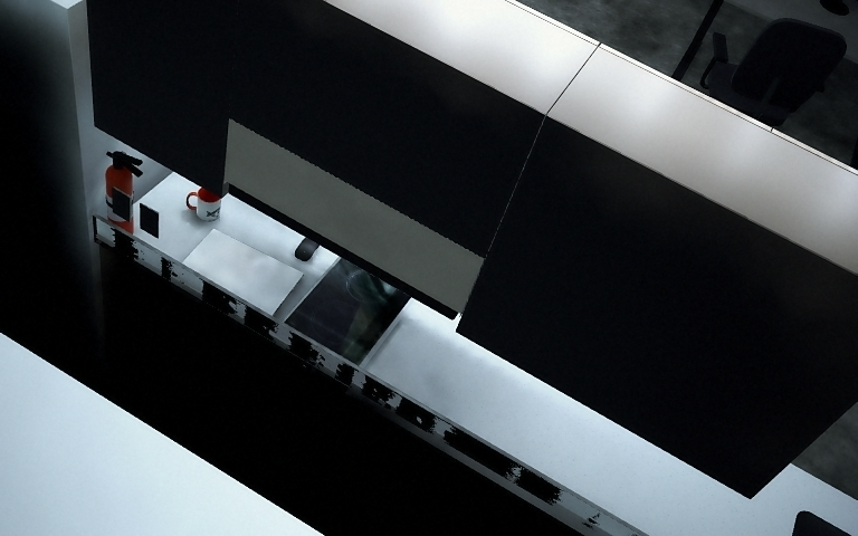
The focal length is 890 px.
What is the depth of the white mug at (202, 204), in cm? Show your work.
Physical size ≈ 12.5 cm
Opposite edges: (187, 195), (220, 214)
Size in the image = √((220 - 187)² + (214 - 195)²) = 38 px
Distance = focal length · physical size / size in the image = 890 · 12.5 / 38 = 292.8 cm
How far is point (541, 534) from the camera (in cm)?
287.5
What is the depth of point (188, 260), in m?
2.96
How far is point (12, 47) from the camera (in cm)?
259.1
